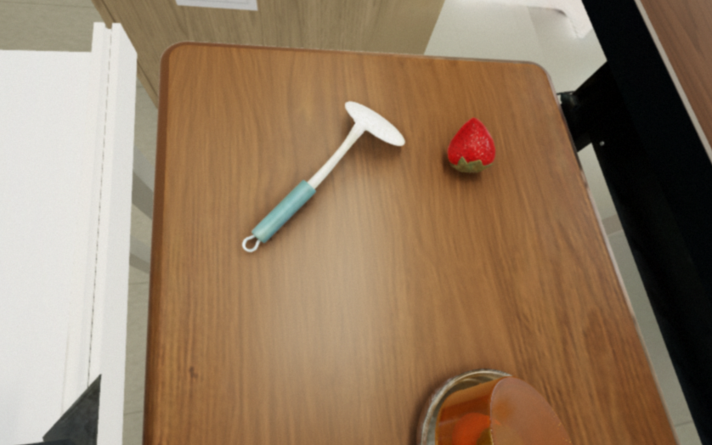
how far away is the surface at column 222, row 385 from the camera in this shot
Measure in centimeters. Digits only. 23.1
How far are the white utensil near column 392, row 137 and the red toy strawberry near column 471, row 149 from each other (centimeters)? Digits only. 6.6
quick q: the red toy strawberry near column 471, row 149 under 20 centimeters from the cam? No.
